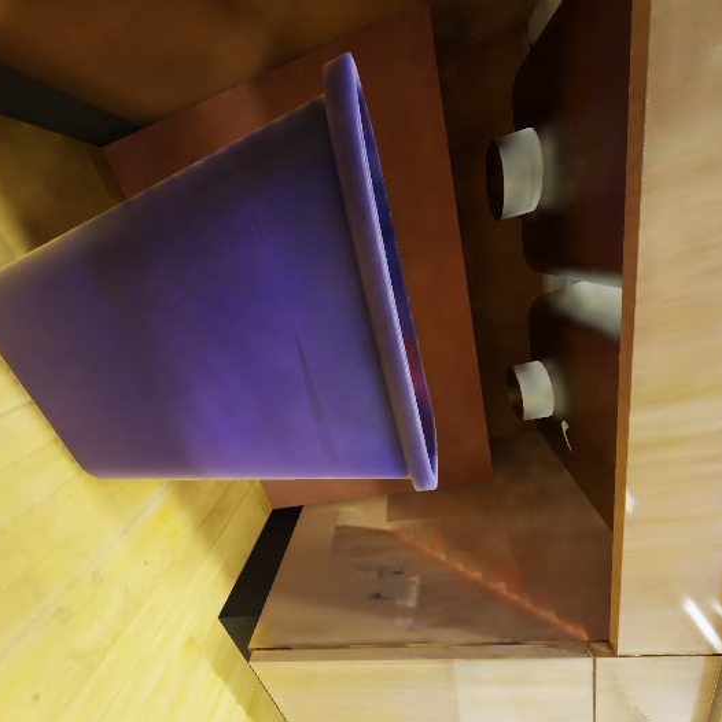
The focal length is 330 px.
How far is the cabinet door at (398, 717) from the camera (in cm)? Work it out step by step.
Actual size ≈ 54.8 cm
Opposite edges: (284, 717), (591, 717)
Size in pixels = 591 − 284 = 307 px
Distance from the camera = focal length × actual size / size in pixels = 330 × 54.8 / 307 = 58.9 cm
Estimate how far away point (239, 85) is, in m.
0.557
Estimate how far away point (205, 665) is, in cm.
62.5
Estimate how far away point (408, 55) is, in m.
0.515
